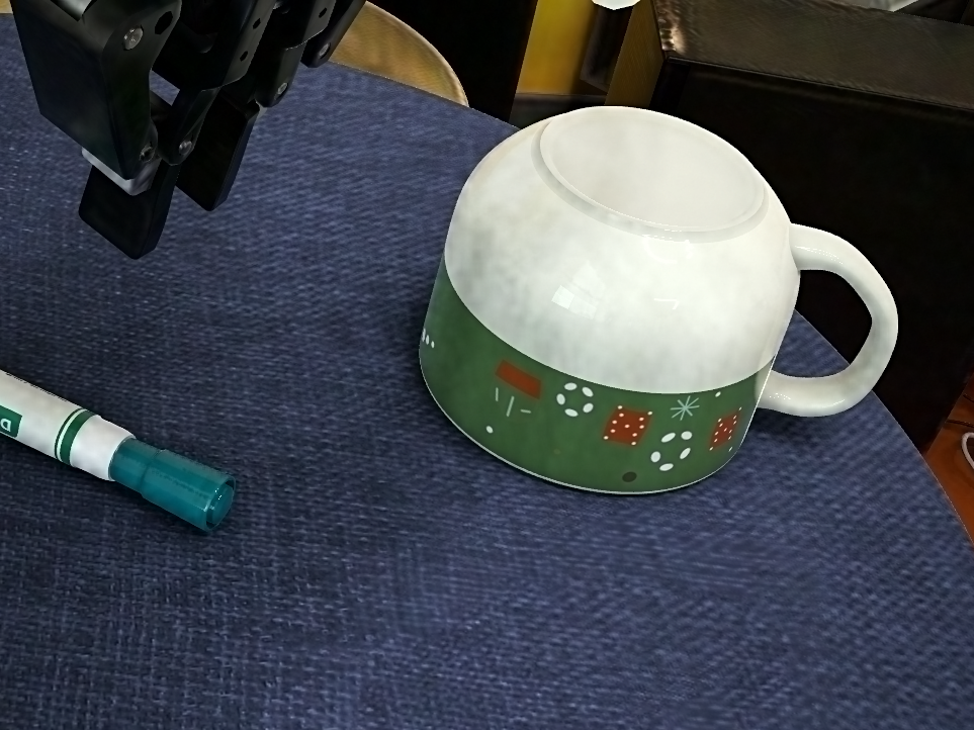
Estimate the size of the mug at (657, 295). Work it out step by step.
Physical size ≈ 12.2 cm
Endpoints: (515, 467), (760, 173)
Size in pixels = √((760 - 515)² + (467 - 173)²) = 383 px
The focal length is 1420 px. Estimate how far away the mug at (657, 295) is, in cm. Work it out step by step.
Distance = focal length × physical size / size in pixels = 1420 × 12.2 / 383 = 45.2 cm
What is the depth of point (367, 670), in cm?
39.2
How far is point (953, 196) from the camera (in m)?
1.434
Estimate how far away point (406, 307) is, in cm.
52.0
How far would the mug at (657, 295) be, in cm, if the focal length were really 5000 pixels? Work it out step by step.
Distance = focal length × physical size / size in pixels = 5000 × 12.2 / 383 = 159.3 cm
